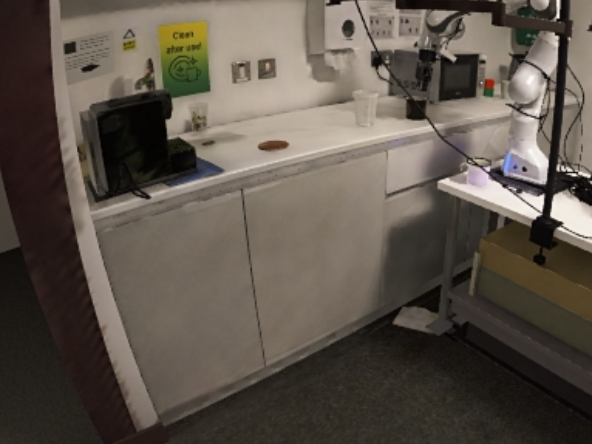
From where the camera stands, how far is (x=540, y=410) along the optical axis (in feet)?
4.808

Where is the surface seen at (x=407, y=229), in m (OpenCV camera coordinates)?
(0.470, 0.032, 1.909)

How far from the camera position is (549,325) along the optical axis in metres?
1.408

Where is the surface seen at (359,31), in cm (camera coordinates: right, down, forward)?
(26.5, -85.9, 194.6)

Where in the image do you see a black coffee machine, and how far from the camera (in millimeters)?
(136, 129), 1190 millimeters

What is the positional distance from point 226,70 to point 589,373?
5.800 feet

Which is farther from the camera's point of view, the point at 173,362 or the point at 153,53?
the point at 153,53

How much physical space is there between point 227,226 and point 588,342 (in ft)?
4.070

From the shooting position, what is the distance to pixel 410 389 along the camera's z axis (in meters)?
1.672

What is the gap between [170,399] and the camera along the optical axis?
4.880ft

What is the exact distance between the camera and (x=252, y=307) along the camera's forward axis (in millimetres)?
1565

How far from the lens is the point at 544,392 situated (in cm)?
147.3

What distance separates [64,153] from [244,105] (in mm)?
1003

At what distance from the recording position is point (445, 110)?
2.024 metres

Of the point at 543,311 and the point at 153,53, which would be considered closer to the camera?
the point at 543,311

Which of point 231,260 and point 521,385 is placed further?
point 521,385

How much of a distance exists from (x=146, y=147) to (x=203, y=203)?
9.21 inches

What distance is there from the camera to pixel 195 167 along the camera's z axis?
4.387 feet

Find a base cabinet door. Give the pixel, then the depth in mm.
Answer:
(323, 251), 1668 mm
